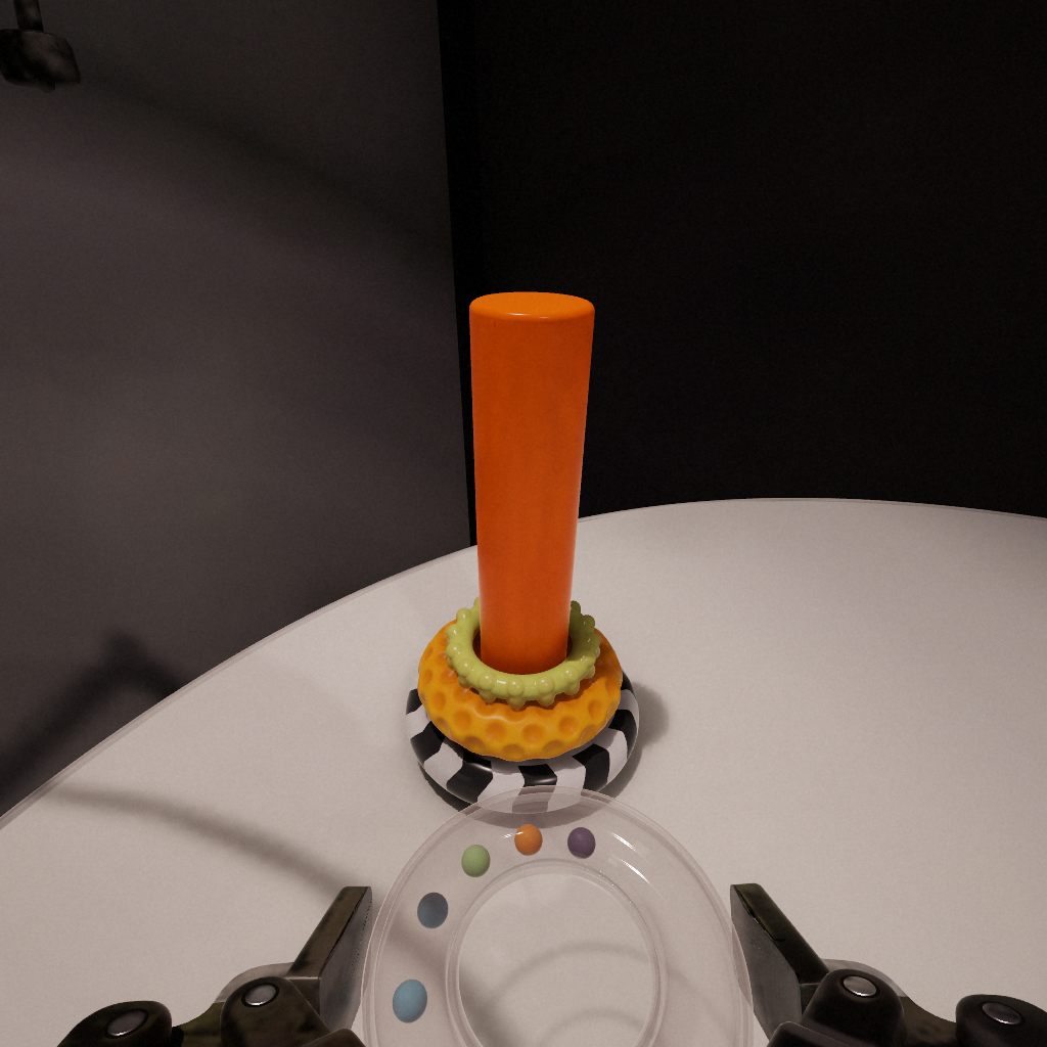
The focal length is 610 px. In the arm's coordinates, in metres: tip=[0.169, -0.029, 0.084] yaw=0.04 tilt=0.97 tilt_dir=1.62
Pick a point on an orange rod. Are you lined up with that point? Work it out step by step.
Orange rod: pixel (509, 373)
Where the gripper would land if lowered straight down: (549, 1020)
Gap right in the image ≈ -0.009 m
Gap up in the image ≈ 0.095 m
Image right, in the arm's axes = (cos(yaw), sin(yaw)) = (cos(0.04), sin(0.04)) = (0.999, 0.040)
Image up, in the arm's axes = (-sin(yaw), cos(yaw)) = (-0.040, 0.999)
Move = gap right × image right + gap up × image up = -0.009 × (0.999, 0.040) + 0.095 × (-0.040, 0.999) = (-0.013, 0.095) m
Target = tip + move = (0.169, -0.029) + (-0.013, 0.095) = (0.156, 0.066) m
Length of the move = √((-0.013)² + 0.095²) = 0.096 m
Lined up (within 0.02 m)? 0.096 ≥ 0.02, so no
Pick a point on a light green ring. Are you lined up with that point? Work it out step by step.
Light green ring: pixel (522, 690)
Where the gripper would land if lowered straight down: (549, 1020)
Gap right in the image ≈ -0.008 m
Gap up in the image ≈ 0.082 m
Image right, in the arm's axes = (cos(yaw), sin(yaw)) = (cos(0.04), sin(0.04)) = (0.999, 0.040)
Image up, in the arm's axes = (-sin(yaw), cos(yaw)) = (-0.040, 0.999)
Move = gap right × image right + gap up × image up = -0.008 × (0.999, 0.040) + 0.082 × (-0.040, 0.999) = (-0.011, 0.082) m
Target = tip + move = (0.169, -0.029) + (-0.011, 0.082) = (0.158, 0.053) m
Length of the move = √((-0.011)² + 0.082²) = 0.083 m
Lined up (within 0.02 m)? 0.083 ≥ 0.02, so no
